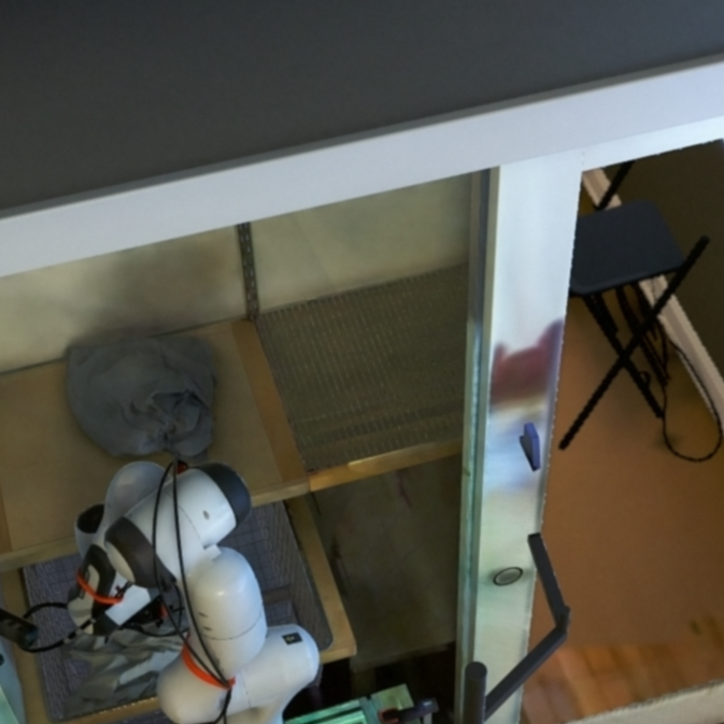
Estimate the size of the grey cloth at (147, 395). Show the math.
Actual span: about 30.1 cm
Opposite edges: (65, 388), (214, 402)
Apparent span = sqrt((214 - 65)^2 + (402 - 388)^2) = 150 px
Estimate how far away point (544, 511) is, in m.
2.550
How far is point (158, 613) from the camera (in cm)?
251.0
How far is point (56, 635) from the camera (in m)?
2.923
